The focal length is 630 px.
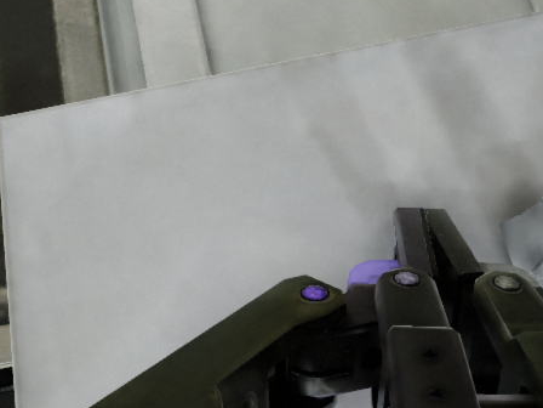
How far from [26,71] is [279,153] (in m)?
0.47

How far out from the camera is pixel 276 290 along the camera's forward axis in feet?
0.39

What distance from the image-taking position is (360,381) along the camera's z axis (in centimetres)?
12.4

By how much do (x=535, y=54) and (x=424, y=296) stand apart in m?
0.12

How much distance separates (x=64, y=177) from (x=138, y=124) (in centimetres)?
2.7

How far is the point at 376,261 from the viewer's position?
5.56 inches

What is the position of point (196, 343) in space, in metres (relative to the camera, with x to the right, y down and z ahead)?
(-0.012, 0.023, 0.105)

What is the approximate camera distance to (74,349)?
6.73 inches

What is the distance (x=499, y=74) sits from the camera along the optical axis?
0.20 metres

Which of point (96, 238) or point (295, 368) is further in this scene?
point (96, 238)

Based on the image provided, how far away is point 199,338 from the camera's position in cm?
10.6

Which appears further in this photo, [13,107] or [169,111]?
[13,107]

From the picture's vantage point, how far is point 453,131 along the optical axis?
0.19 meters

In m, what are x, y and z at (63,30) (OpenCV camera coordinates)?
(-0.195, -0.162, 0.610)

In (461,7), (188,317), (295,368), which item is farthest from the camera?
(461,7)

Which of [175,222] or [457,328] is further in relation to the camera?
[175,222]

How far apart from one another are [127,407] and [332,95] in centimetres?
13.1

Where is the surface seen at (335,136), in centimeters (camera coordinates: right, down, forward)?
(1.9, -2.0, 19.2)

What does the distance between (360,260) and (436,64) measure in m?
0.07

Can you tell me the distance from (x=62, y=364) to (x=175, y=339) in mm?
31

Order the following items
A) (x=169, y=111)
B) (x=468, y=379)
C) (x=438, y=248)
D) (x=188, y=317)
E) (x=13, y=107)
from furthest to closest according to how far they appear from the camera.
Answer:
(x=13, y=107), (x=169, y=111), (x=188, y=317), (x=438, y=248), (x=468, y=379)

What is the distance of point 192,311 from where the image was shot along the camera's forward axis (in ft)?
0.57

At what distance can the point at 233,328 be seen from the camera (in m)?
0.11
